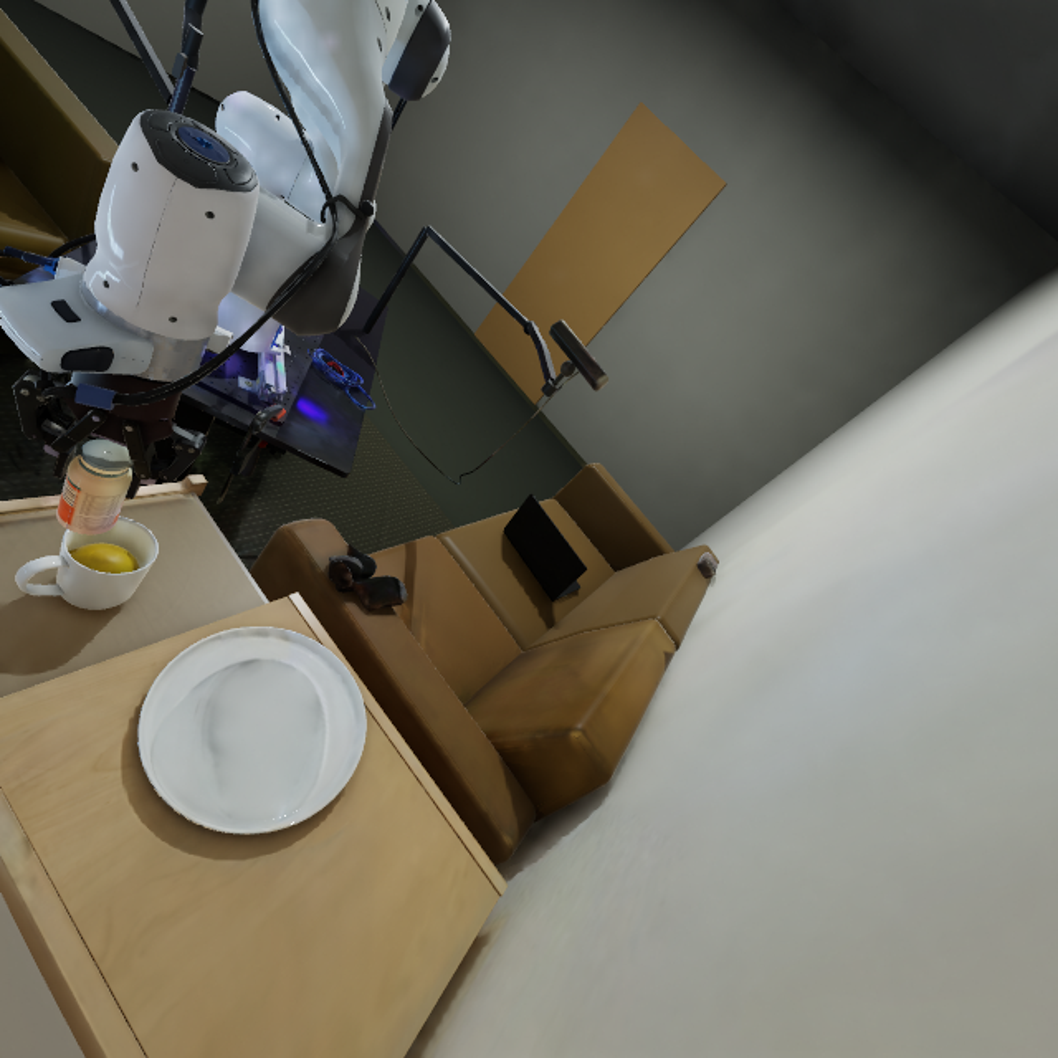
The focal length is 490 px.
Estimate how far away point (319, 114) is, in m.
0.486
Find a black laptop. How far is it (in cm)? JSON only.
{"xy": [546, 562], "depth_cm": 172.0}
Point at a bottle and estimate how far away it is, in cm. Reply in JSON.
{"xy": [90, 514], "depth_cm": 50.6}
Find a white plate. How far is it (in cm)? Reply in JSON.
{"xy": [233, 713], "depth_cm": 61.3}
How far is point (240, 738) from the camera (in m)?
0.600
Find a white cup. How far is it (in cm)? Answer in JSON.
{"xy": [100, 597], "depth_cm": 60.3}
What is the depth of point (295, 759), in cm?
62.4
